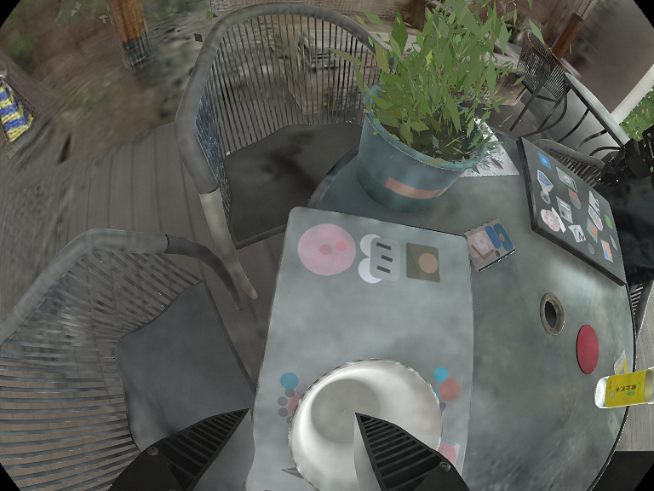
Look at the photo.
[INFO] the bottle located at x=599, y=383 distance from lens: 9.5 inches.
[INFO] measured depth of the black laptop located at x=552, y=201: 14.3 inches.
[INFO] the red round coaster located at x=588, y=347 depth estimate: 11.0 inches.
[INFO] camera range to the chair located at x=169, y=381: 17.8 inches.
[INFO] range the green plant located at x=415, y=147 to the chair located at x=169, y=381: 23.8 inches.
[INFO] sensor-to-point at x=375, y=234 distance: 11.3 inches.
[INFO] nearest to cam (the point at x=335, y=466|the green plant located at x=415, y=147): The point at x=335, y=466.
